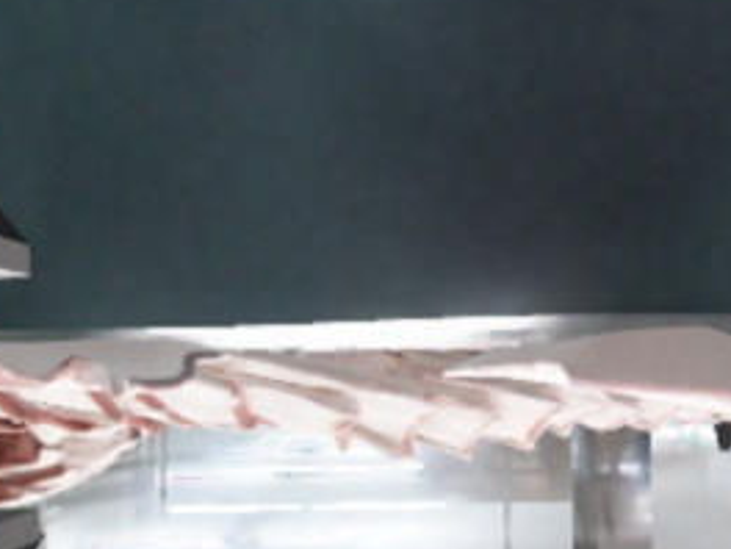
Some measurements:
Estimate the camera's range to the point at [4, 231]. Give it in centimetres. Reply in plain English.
The distance from the camera to the point at [4, 231] is 14.5 centimetres.
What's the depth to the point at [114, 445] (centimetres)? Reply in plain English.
From the viewpoint of this photo, the point at [114, 445] is 127.1 centimetres away.
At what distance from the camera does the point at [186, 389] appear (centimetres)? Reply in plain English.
The estimated depth of the point at [186, 389] from the camera is 57.8 centimetres.
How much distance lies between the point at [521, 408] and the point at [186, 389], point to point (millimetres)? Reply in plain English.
Between the point at [521, 408] and the point at [186, 389], the distance is 264 millimetres.
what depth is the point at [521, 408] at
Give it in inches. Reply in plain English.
In camera coordinates, the point at [521, 408] has a depth of 24.0 inches.
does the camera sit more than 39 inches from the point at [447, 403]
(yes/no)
no
